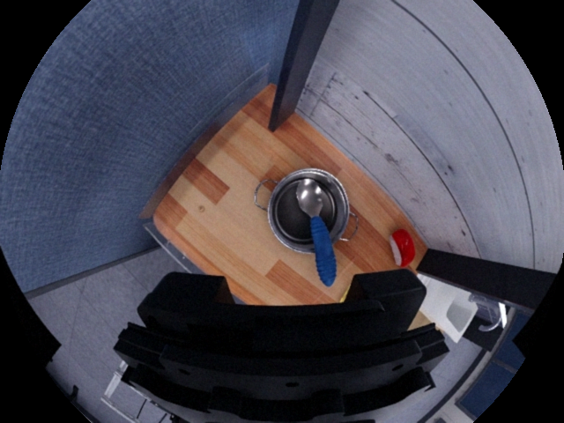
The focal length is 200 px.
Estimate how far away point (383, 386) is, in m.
0.028
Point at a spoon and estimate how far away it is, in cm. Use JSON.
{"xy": [309, 193], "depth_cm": 25.1}
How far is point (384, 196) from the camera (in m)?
0.269
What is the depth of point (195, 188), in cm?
23.9
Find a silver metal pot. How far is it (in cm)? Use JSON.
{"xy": [293, 223], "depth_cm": 25.2}
